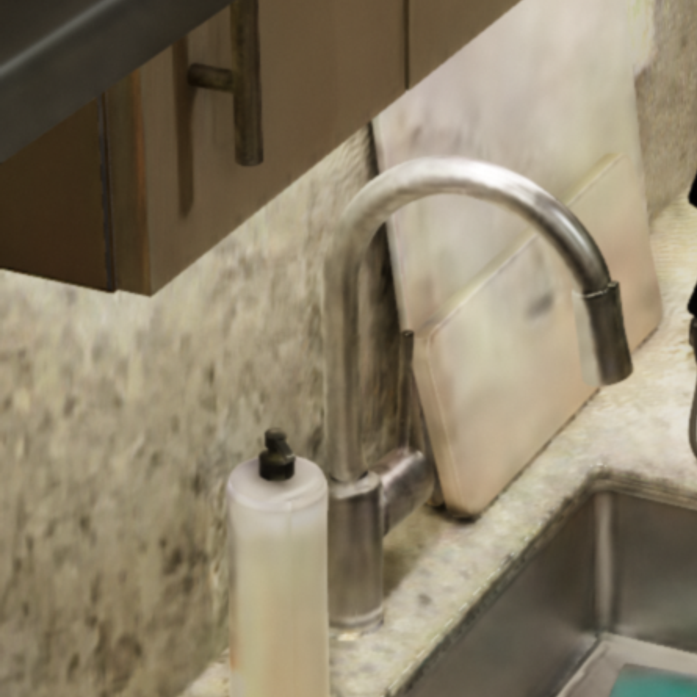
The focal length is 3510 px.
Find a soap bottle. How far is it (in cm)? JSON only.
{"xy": [282, 650], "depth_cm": 224.9}
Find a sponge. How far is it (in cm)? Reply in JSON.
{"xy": [653, 689], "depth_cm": 256.1}
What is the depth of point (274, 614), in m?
2.235
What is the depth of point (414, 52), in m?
1.737
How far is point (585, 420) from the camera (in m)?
2.672
